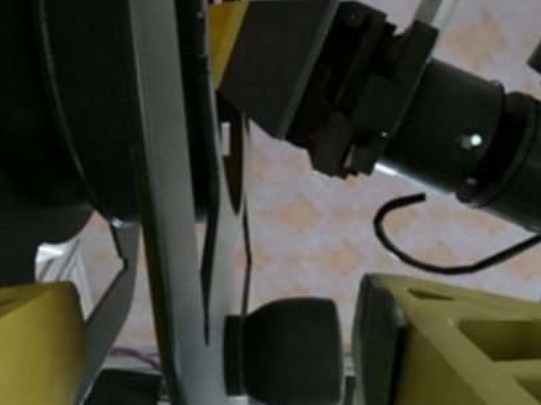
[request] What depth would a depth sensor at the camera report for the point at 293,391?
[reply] 0.116 metres
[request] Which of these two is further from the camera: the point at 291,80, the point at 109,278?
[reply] the point at 109,278
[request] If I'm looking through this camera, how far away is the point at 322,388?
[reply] 0.116 metres
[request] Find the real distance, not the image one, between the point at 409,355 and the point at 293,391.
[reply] 0.067 metres
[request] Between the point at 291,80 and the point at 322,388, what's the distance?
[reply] 0.131 metres
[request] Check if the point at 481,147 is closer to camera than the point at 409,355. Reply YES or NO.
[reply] NO
